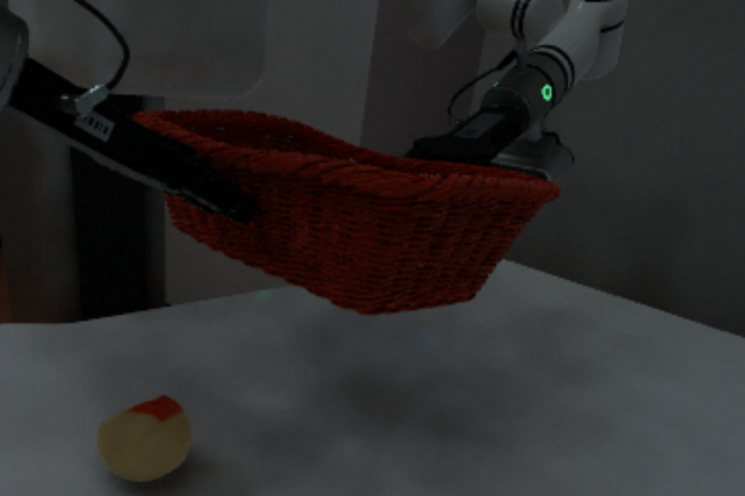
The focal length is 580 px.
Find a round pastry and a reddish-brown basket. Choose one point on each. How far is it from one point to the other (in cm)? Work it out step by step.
Round pastry: at (140, 451), depth ~ 35.5 cm
Reddish-brown basket: at (359, 202), depth ~ 31.2 cm
Offset across the image ~ 19.3 cm
Depth offset = 35.5 - 31.2 = 4.3 cm
Straight-line distance = sqrt(offset across the image**2 + depth offset**2) = sqrt(19.3**2 + 4.3**2) = 19.8 cm
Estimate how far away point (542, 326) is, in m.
0.737
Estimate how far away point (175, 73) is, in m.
0.531
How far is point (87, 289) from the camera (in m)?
0.738
